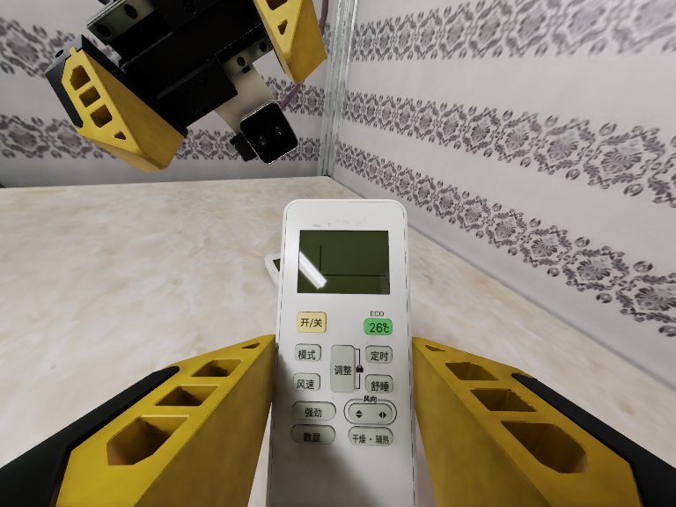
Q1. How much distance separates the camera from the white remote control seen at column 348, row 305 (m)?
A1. Estimated at 0.084 m.

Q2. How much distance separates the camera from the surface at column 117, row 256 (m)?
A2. Estimated at 0.281 m.

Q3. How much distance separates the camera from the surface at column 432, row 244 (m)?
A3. Estimated at 0.435 m.

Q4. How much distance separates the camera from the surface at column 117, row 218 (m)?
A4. Estimated at 0.349 m.

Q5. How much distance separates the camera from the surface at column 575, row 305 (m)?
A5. Estimated at 0.321 m.

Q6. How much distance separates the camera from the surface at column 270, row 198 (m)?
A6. Estimated at 0.502 m.

